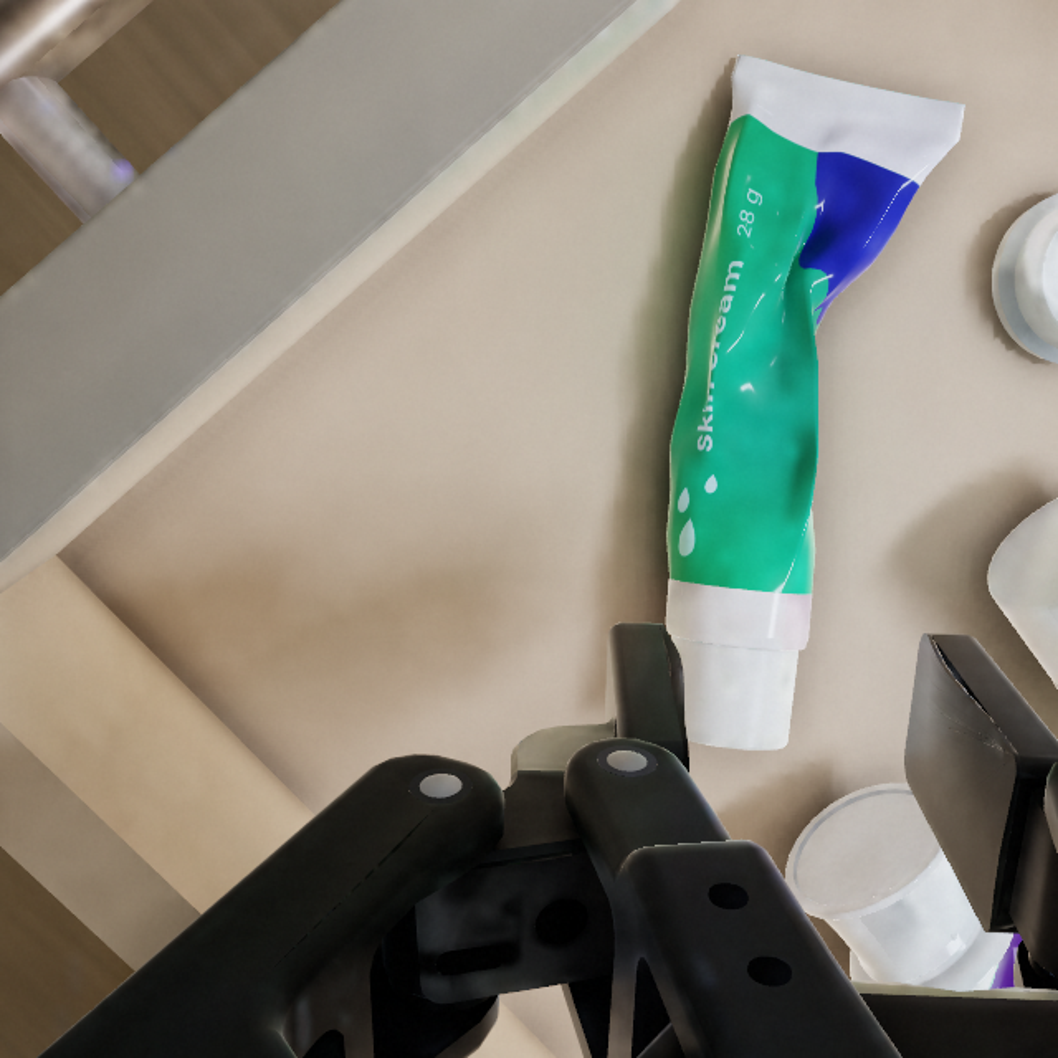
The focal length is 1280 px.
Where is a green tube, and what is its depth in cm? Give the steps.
Location: (830, 184)
Edges: (724, 644), (850, 82)
Span in pixels = √((850 - 724)² + (644 - 82)²) = 576 px
Actual span ≈ 9.8 cm
Depth = focal length · actual span / span in pixels = 1280 · 9.8 / 576 = 21.8 cm
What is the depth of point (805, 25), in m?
0.227
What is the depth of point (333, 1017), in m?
0.100
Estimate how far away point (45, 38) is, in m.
0.146
